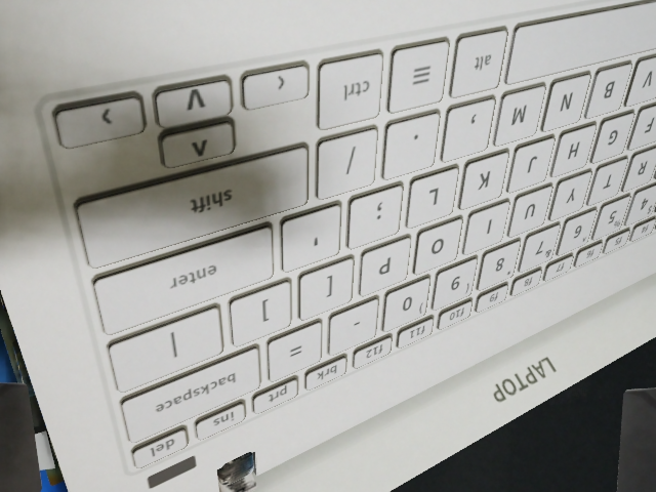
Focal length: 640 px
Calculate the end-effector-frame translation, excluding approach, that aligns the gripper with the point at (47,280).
For the TCP to aim directly at the point at (47,280), the required in-plane correction is 51 mm left and 9 mm up.
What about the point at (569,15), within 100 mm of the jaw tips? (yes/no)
No.
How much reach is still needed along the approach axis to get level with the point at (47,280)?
The forward offset of the point at (47,280) from the gripper's fingertips along the approach axis is 41 mm.
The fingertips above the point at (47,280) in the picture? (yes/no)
No.
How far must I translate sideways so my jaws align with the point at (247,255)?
To be in line with the point at (247,255), the fingertips should slide 18 mm left.
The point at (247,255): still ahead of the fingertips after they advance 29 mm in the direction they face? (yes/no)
Yes.
